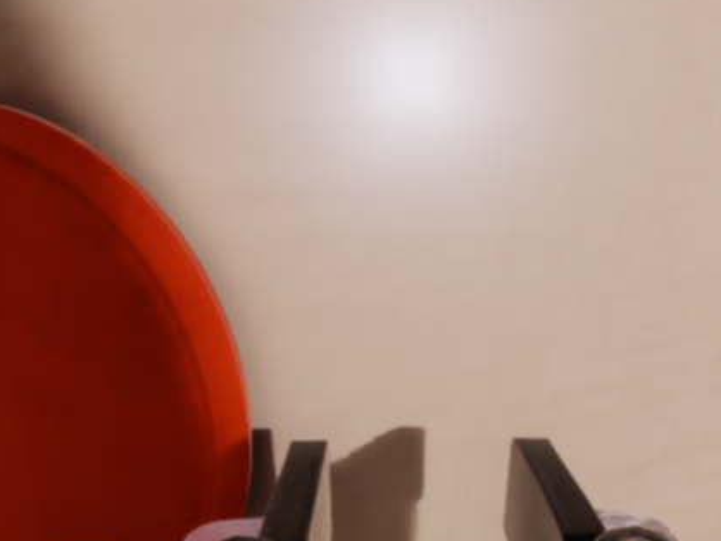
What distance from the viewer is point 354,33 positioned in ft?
0.418

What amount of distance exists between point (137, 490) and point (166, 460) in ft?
0.036

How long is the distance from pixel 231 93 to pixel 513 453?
9.6 cm

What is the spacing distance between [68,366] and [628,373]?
0.485 feet

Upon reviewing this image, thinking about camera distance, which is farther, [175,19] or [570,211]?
[570,211]

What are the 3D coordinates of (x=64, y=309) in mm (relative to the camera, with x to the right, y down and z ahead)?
(-63, 8, 113)

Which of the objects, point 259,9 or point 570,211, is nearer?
point 259,9

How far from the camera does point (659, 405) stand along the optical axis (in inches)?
6.23

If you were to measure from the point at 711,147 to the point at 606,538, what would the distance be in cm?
13.8

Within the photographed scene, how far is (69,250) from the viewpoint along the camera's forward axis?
112 millimetres

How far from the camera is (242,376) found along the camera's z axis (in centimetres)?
12.6

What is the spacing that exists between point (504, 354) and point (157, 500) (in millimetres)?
93

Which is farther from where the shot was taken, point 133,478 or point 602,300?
point 602,300

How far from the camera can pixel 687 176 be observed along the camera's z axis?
15.1cm

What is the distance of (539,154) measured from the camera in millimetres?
140

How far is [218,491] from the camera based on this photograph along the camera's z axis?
0.123m

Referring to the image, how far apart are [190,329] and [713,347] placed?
0.156 meters

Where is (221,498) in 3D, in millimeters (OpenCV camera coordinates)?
(-32, 52, 123)

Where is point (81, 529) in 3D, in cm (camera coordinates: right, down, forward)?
(-6.8, 6.1, 11.8)

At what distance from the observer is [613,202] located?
0.480 ft

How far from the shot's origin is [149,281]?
11.6cm
